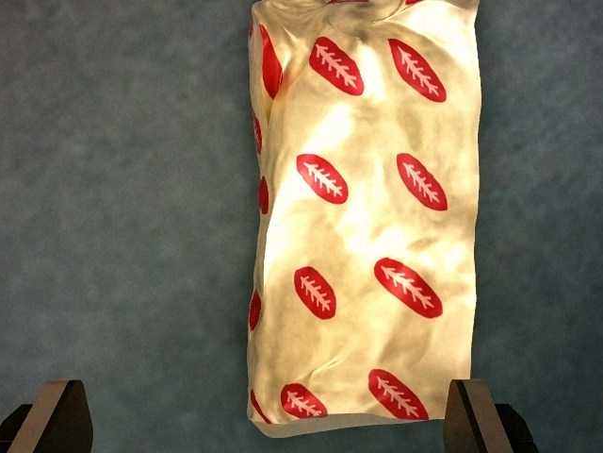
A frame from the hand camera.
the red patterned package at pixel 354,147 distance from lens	18.1 centimeters
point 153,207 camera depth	22.3 centimeters
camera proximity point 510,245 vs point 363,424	point 363,424
